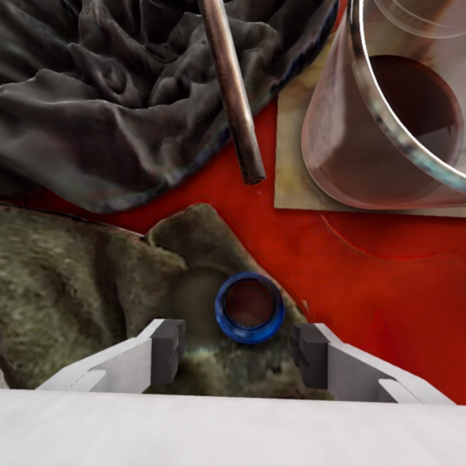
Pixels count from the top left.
<question>Left of the end effector or right of it, where's the surface at column 261, row 363?</question>
<answer>right</answer>
<question>What forward distance along the approach axis separates the fingertips from the surface at column 84, row 66?</question>
<answer>11mm</answer>
<question>Distance from the jaw tips to the blue bottle cap along the approach axis?</question>
<answer>19mm</answer>
<question>what sideways move puts the gripper in line with the blue bottle cap?</question>
<answer>right 3mm</answer>
<question>Up or down, going by the wrist camera, to point the end effector at the surface at column 0, row 70?</question>
<answer>up</answer>
<question>What's the approach distance from the fingertips to the surface at column 0, row 70?</question>
<answer>7mm</answer>
<question>So how far away from us is the surface at column 261, row 363 in this picture?</question>
<answer>92mm</answer>
<question>To center the surface at column 84, row 66 on the gripper's axis, what sideways and vertical motion is required?</question>
<answer>left 92mm, up 152mm</answer>
